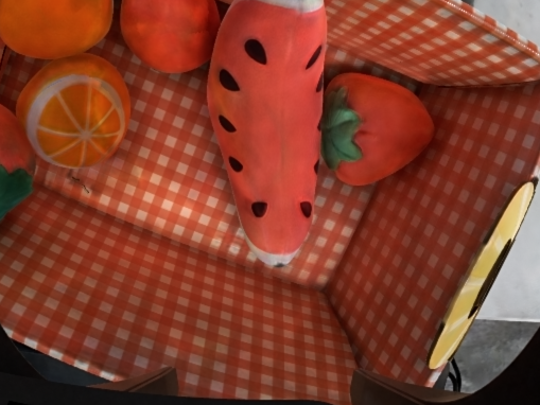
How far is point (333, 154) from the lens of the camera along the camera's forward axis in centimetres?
22.8

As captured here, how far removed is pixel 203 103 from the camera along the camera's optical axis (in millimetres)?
240

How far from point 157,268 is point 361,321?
10.4 centimetres

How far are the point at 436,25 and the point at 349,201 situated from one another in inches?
4.52

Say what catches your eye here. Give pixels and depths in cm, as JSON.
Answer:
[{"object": "red toy watermelon slice", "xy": [259, 87], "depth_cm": 18.8}]

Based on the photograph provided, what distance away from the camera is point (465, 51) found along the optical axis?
6.99 inches

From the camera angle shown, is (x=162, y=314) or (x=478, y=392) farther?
(x=162, y=314)

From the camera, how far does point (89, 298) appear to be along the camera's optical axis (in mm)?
199

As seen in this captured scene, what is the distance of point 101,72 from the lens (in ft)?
0.642

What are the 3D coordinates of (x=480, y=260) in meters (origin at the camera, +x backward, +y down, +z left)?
(-0.152, 0.021, -0.069)

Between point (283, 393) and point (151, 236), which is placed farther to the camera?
point (151, 236)

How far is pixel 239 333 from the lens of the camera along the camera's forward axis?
222 millimetres

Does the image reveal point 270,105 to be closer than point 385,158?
Yes

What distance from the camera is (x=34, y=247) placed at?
0.675ft

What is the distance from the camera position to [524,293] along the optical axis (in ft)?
1.008

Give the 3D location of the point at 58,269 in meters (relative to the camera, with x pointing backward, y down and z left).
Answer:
(-0.203, 0.032, 0.092)

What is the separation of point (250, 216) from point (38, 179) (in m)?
0.115

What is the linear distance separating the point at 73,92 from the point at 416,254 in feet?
0.548
